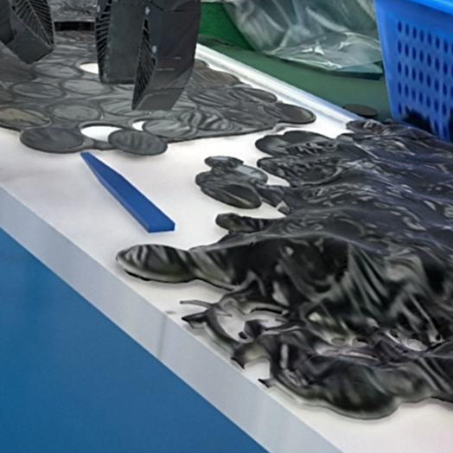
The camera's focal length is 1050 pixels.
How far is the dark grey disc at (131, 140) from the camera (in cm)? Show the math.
True size ≈ 3.9 cm
Edge pixels: (108, 136), (167, 148)
Apparent size = √((167 - 108)² + (148 - 136)²) = 60 px
Depth = focal length · true size / apparent size = 1050 · 3.9 / 60 = 68.2 cm
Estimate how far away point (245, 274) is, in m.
0.514
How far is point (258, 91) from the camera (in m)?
0.841
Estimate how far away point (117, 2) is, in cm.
66.7
